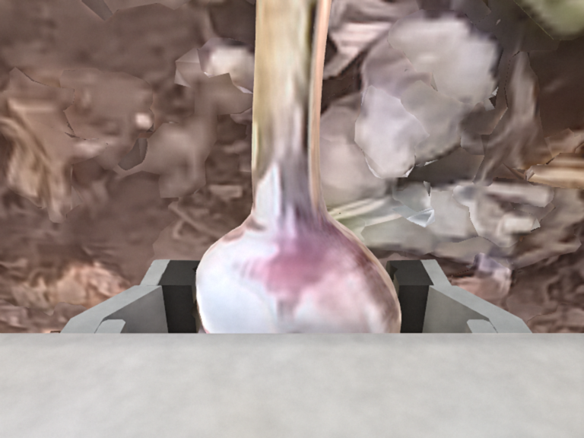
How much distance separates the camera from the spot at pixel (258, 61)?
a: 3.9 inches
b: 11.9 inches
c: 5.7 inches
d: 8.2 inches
a
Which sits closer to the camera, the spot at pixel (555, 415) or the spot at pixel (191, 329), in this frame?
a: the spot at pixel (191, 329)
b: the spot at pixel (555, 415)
b
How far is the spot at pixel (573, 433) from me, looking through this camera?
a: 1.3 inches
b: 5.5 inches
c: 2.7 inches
c
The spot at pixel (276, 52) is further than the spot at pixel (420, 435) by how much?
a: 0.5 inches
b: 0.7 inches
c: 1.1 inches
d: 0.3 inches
c
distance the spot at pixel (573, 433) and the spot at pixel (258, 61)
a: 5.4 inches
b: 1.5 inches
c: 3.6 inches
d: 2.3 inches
c
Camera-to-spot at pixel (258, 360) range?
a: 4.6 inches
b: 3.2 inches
b
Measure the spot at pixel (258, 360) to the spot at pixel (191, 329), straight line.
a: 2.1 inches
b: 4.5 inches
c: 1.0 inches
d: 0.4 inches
a
